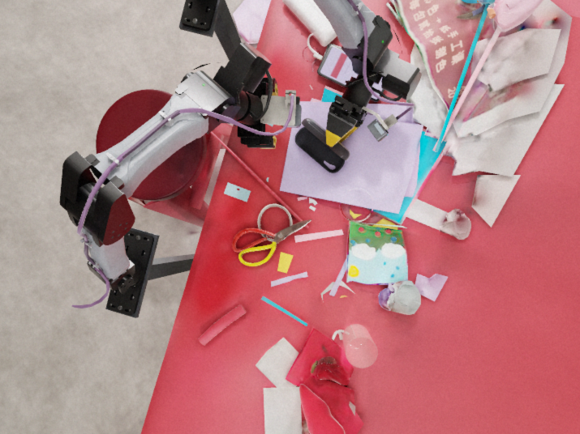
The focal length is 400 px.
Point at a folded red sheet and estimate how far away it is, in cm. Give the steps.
Pixel: (334, 419)
Opposite edges: (303, 411), (354, 396)
Size in pixels = √((354 − 303)² + (411 − 396)²) = 53 px
Actual size ≈ 12.7 cm
Depth = focal length × actual size / size in pixels = 400 × 12.7 / 53 = 95.8 cm
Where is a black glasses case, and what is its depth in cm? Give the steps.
Pixel: (314, 138)
Opposite edges: (300, 128), (343, 165)
Size in pixels = √((343 − 300)² + (165 − 128)²) = 57 px
Actual size ≈ 13.1 cm
Depth = focal length × actual size / size in pixels = 400 × 13.1 / 57 = 91.9 cm
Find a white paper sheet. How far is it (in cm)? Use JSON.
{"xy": [519, 132], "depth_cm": 90.4}
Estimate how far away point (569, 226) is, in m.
0.916
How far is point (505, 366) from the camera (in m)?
0.937
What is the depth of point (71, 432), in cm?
178.5
